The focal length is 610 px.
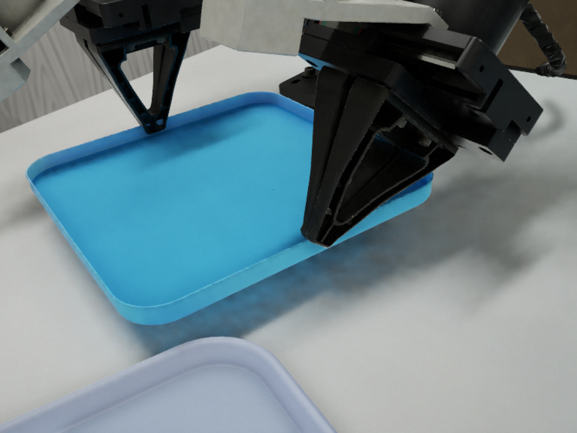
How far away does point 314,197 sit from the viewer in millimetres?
279

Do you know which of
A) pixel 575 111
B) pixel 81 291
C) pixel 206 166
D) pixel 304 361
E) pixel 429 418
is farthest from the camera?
pixel 575 111

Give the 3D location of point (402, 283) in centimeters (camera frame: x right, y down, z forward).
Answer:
(5.8, 3.4, 31.2)

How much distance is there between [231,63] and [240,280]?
0.411m

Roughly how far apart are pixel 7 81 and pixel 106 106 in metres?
0.228

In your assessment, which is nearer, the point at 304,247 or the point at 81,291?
the point at 304,247

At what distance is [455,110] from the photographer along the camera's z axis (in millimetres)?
264

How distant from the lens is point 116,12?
1.074 feet

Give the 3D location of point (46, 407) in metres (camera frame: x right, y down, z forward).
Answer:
(-0.098, 0.077, 0.247)

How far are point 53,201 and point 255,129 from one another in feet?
0.467

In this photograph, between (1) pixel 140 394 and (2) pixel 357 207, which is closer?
(1) pixel 140 394

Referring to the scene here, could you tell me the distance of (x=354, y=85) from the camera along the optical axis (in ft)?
0.847

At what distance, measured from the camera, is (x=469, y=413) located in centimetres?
24.2

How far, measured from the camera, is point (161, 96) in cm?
41.0

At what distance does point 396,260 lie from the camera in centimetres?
32.9

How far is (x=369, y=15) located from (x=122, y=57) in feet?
0.649

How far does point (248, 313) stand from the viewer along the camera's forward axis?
30.4 centimetres
